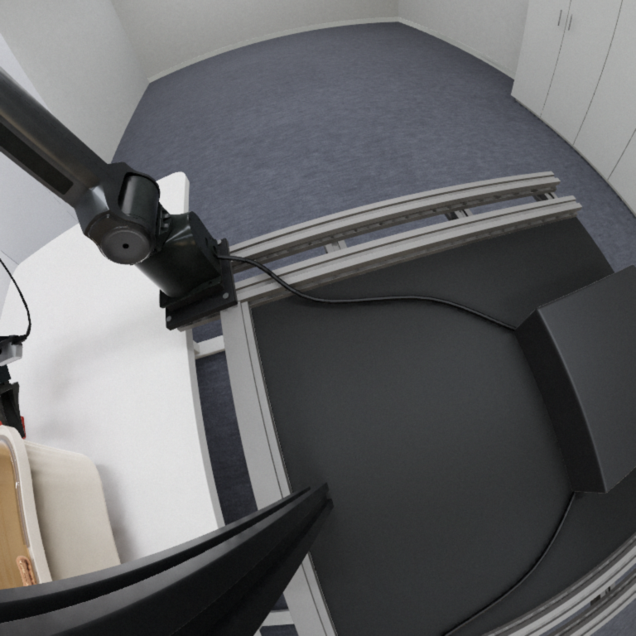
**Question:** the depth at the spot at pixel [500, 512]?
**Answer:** 10.3 inches

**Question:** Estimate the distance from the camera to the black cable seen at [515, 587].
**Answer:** 8.2 inches

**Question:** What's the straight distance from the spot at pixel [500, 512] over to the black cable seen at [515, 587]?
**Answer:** 4.2 inches

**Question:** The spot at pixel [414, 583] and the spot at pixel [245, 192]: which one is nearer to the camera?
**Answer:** The spot at pixel [414, 583]

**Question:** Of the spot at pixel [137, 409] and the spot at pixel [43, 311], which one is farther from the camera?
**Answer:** The spot at pixel [43, 311]

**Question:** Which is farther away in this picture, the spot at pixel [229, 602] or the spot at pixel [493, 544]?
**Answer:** The spot at pixel [493, 544]

